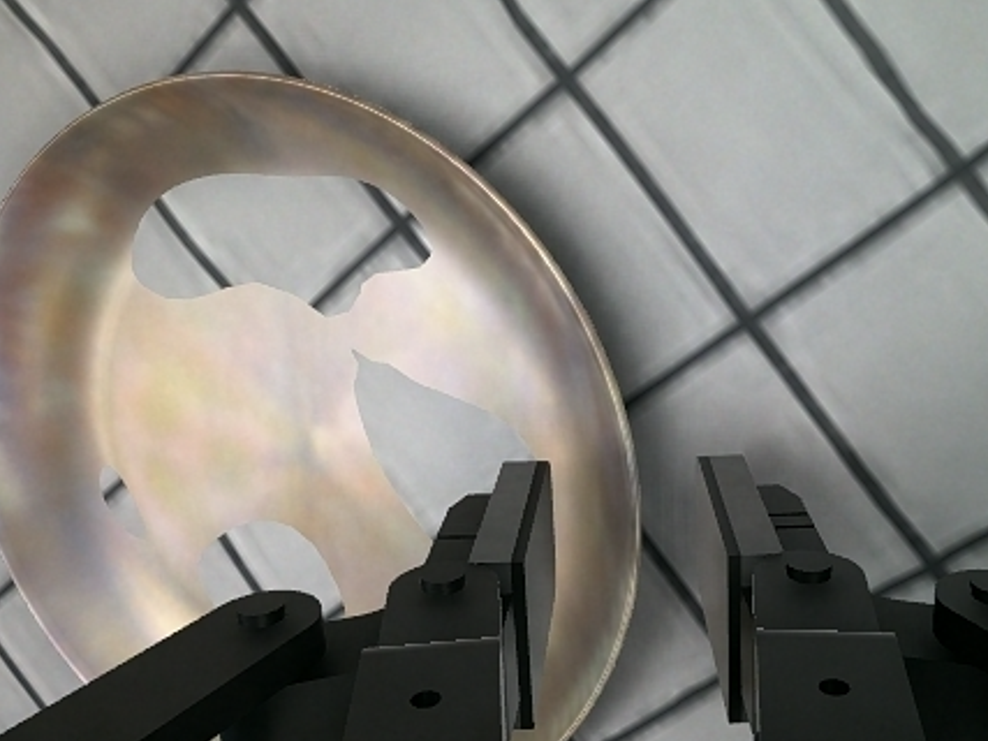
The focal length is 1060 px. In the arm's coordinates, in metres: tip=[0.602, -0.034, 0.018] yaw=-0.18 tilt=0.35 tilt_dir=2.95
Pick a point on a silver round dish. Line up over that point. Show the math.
Silver round dish: pixel (264, 445)
Going straight down, the gripper lands at: (671, 480)
Offset right in the image ≈ -0.080 m
Offset up in the image ≈ 0.000 m
Image right, in the arm's axes = (cos(yaw), sin(yaw)) = (cos(-0.18), sin(-0.18)) = (0.984, -0.179)
Image up, in the arm's axes = (-sin(yaw), cos(yaw)) = (0.179, 0.984)
Move = offset right · image right + offset up · image up = -0.080 · (0.984, -0.179) + 0.000 · (0.179, 0.984) = (-0.079, 0.014) m
Target = tip + move = (0.602, -0.034) + (-0.079, 0.014) = (0.523, -0.020) m
Distance to move = √((-0.079)² + 0.014²) = 0.080 m
Already lined up (within 0.02 m)? 0.080 ≥ 0.02, so no
